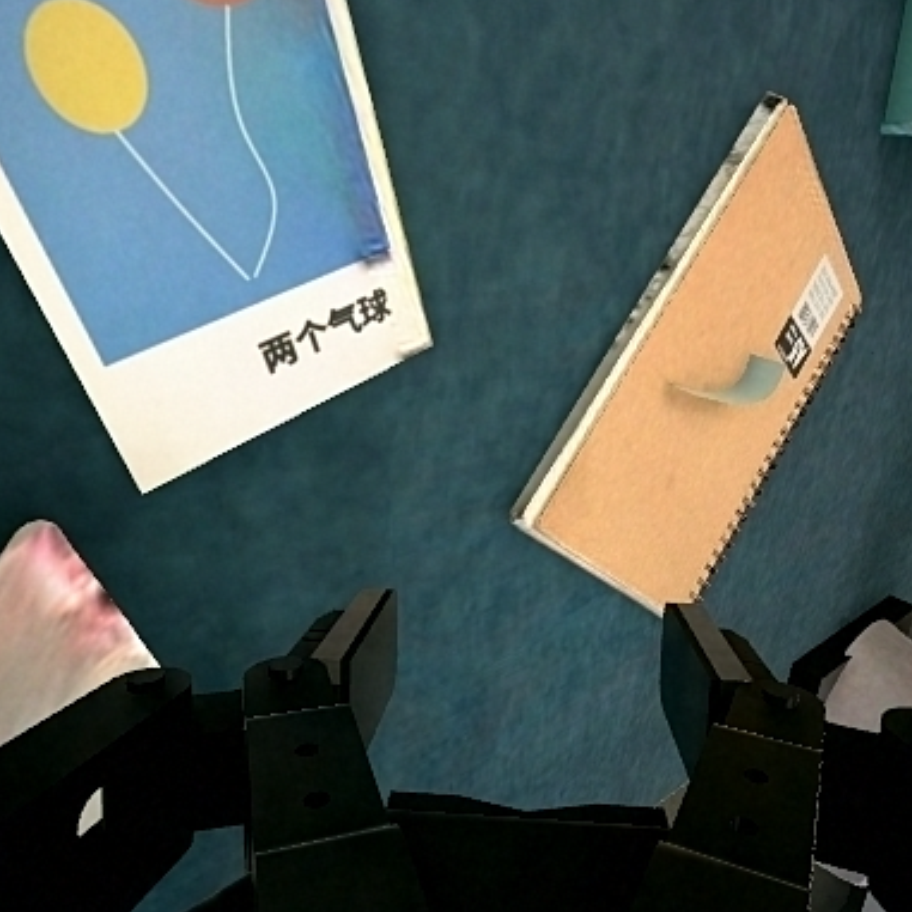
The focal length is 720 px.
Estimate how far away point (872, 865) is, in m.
0.095
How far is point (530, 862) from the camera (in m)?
0.071
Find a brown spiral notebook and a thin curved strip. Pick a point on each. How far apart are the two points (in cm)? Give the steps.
Brown spiral notebook: pixel (783, 262), depth ~ 34.5 cm
Thin curved strip: pixel (755, 391), depth ~ 34.0 cm
Difference in the image plane ~ 6.3 cm
Depth difference = 34.5 - 34.0 = 0.5 cm
Straight-line distance = sqrt(difference in the image plane**2 + depth difference**2) = sqrt(6.3**2 + 0.5**2) = 6.3 cm
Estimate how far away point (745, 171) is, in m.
0.305
